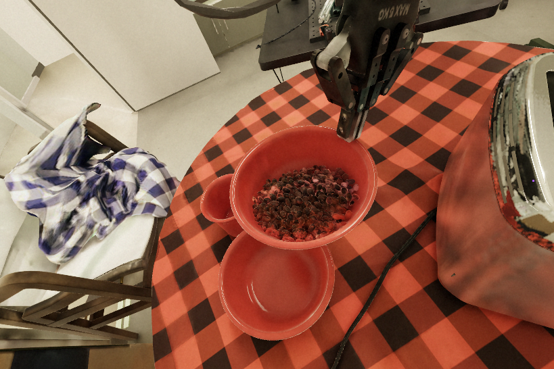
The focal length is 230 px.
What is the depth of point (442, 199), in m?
0.320
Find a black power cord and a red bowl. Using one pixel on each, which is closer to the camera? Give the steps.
Black power cord: pixel (431, 215), depth: about 35.5 cm
Red bowl: pixel (304, 144), depth: about 30.9 cm
Compare the depths: 30.9 < 35.5
Closer to the camera: red bowl
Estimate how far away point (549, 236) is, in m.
0.160
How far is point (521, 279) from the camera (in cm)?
20.1
